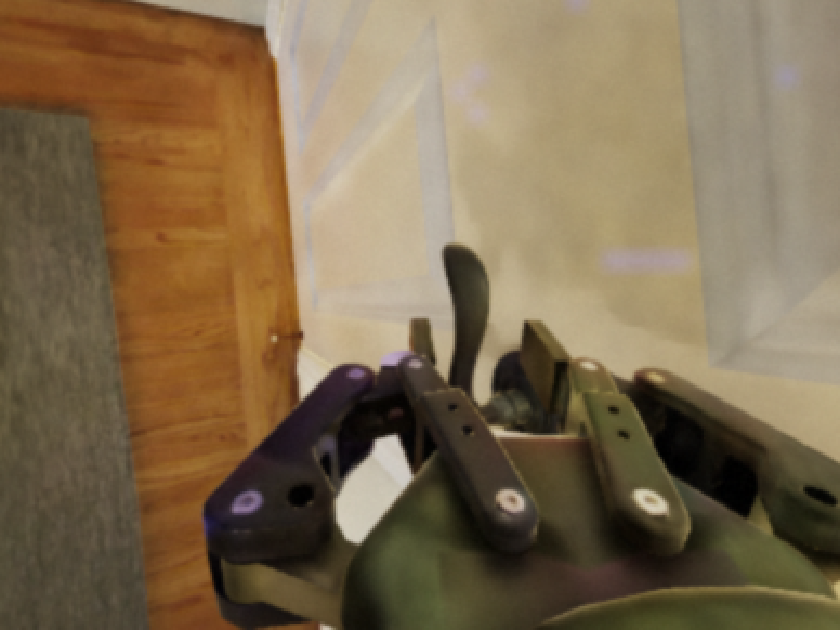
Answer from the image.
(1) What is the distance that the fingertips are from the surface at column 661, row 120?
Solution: 11.9 cm
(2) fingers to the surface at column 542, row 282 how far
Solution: 7.5 cm
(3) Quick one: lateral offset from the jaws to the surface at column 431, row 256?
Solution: 0.5 cm to the left
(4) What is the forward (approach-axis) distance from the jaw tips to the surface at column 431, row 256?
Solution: 18.0 cm
